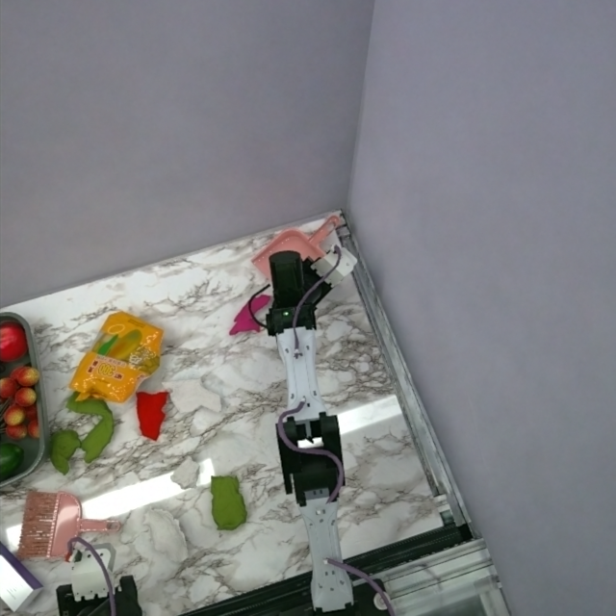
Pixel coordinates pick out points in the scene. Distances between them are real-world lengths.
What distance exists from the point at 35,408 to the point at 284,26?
0.860m

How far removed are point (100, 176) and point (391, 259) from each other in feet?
1.792

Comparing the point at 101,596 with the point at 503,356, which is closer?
the point at 503,356

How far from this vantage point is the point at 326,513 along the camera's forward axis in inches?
31.10

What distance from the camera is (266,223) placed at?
3.999ft

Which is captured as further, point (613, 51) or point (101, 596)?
point (101, 596)

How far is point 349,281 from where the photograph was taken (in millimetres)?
1186

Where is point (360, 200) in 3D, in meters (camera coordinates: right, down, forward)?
(0.111, -0.228, 1.126)

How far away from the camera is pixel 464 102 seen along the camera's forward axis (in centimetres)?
57.7

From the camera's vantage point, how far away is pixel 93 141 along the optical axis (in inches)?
32.54

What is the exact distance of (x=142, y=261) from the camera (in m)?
1.203

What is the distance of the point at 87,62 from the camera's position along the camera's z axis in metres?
0.694

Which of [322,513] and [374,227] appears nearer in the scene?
[322,513]

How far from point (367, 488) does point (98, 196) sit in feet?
2.449

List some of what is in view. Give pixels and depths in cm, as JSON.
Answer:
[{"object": "orange snack bag", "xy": [125, 366], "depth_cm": 105.6}, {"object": "red scrap", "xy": [146, 418], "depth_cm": 108.3}]

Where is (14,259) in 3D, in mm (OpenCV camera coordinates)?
(-579, -96, 1047)

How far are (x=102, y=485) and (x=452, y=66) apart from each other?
961 mm

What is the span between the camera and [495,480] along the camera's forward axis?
835 mm
